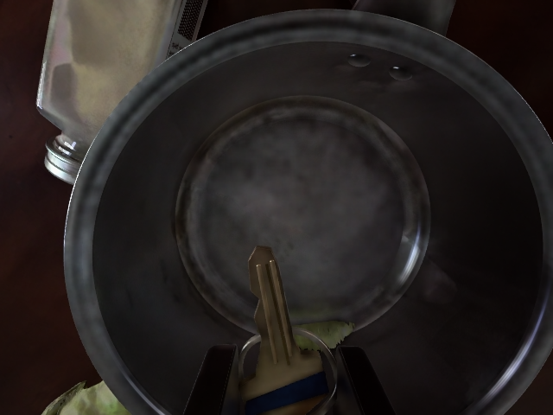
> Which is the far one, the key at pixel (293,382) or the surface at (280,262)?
surface at (280,262)
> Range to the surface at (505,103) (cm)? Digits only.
7.9
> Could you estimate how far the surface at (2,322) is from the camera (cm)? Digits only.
21.1
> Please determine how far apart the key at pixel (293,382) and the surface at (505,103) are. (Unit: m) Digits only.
0.090
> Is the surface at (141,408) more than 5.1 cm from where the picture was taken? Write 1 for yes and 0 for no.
1
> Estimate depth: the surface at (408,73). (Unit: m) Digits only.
0.088
